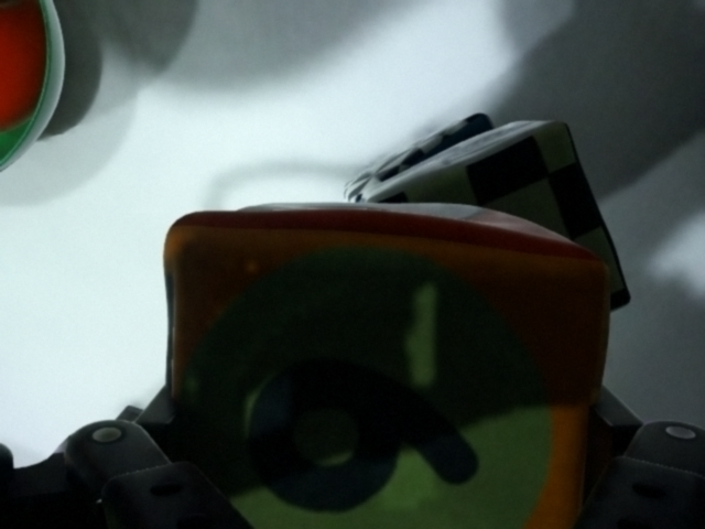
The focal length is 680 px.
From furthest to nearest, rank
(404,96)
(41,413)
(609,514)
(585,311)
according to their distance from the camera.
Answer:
(41,413), (404,96), (585,311), (609,514)

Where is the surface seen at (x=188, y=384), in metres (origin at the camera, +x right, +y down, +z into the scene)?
(-0.029, 0.021, 0.120)

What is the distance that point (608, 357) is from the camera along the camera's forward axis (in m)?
0.420

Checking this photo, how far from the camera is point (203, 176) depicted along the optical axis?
1.317 ft

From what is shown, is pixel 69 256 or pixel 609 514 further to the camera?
pixel 69 256

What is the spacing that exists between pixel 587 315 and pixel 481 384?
2.1cm

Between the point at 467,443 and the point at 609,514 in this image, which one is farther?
the point at 467,443

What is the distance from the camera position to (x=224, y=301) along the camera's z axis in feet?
0.381

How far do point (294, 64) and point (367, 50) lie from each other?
42 millimetres

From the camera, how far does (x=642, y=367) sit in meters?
0.421

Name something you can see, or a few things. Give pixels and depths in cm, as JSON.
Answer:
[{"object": "green bowl", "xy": [30, 131], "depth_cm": 31.7}]

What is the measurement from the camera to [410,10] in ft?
1.268

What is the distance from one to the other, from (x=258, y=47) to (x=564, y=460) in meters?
0.324

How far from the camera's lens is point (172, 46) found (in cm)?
39.0

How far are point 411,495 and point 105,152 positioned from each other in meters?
0.334

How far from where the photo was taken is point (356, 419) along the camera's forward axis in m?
0.120

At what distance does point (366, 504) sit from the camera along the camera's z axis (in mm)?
123

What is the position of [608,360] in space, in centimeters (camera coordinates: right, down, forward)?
(15.7, 5.9, 42.0)
